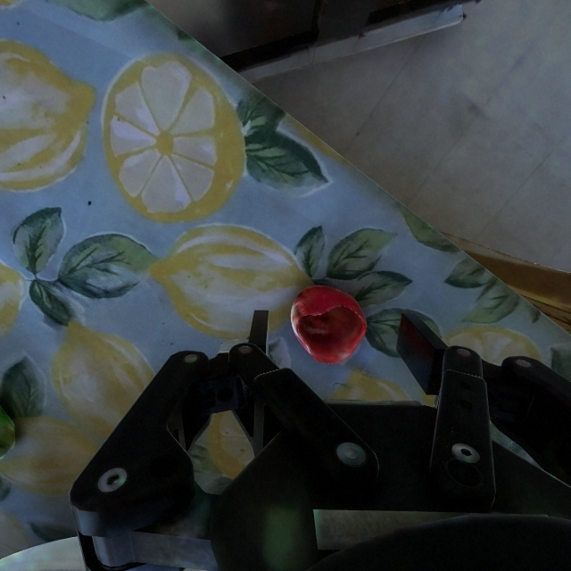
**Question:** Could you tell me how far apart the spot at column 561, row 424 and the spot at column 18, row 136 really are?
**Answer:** 25.9 centimetres.

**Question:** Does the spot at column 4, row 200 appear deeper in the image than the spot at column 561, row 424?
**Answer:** Yes.

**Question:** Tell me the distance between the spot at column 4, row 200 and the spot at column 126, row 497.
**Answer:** 18.8 centimetres.

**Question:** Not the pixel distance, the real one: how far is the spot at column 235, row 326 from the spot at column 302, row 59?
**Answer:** 83.7 centimetres.

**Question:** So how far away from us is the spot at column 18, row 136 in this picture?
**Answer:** 16.7 centimetres.

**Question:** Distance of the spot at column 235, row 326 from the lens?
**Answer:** 20.1 centimetres.

